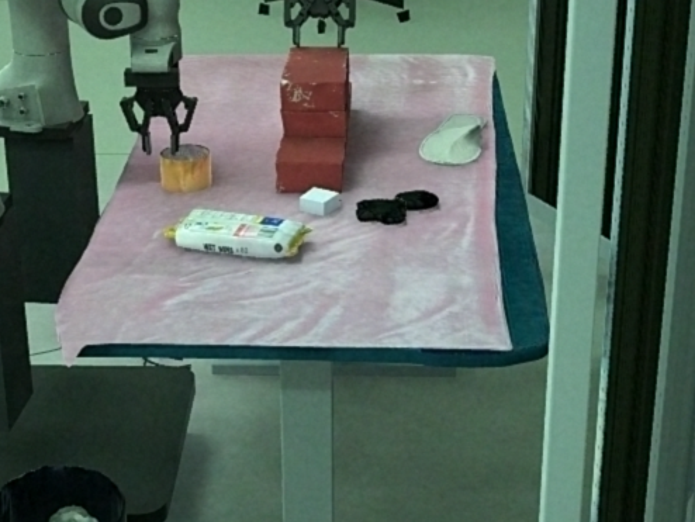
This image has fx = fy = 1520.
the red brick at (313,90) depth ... 2.7 m.
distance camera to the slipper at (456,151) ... 2.8 m.
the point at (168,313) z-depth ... 2.2 m.
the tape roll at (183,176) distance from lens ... 2.6 m.
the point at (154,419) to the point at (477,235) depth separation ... 0.6 m.
